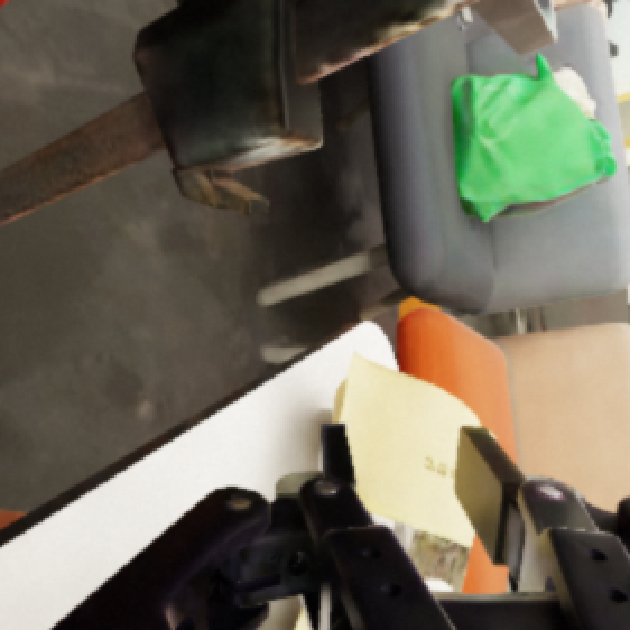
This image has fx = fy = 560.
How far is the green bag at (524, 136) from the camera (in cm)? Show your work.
Actual size: about 34.5 cm
Edge pixels: (455, 157), (593, 117)
Size in pixels = sqrt((593 - 455)^2 + (157 - 117)^2) = 144 px
Depth = focal length * actual size / size in pixels = 560 * 34.5 / 144 = 134.2 cm
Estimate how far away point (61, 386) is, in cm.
86.8
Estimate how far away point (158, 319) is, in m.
1.062
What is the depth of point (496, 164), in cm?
126.4
